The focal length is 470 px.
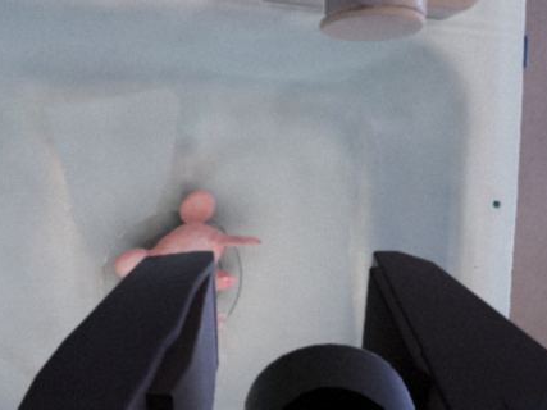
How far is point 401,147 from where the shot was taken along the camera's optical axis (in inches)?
8.19

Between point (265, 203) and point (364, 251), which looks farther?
point (364, 251)

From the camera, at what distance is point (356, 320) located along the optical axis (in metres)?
0.236

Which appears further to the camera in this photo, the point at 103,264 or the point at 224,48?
the point at 103,264

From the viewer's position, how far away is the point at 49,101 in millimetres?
171

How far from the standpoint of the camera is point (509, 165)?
7.36 inches

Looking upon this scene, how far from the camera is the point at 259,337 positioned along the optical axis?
21.6 cm

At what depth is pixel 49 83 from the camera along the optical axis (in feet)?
0.548

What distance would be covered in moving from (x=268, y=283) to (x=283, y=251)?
1.6cm

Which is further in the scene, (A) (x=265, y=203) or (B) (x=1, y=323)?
(A) (x=265, y=203)

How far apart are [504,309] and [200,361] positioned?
168 mm

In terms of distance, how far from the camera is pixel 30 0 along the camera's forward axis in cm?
12.2

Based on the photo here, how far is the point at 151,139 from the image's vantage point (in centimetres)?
18.8

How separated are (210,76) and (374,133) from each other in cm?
8.1

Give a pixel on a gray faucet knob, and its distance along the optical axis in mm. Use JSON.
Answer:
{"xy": [383, 17], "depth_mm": 100}

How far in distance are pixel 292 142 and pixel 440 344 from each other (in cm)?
15.7

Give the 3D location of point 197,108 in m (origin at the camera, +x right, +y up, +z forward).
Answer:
(-0.031, 0.040, 0.194)

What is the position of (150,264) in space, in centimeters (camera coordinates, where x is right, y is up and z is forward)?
(-2.1, -1.0, 7.9)
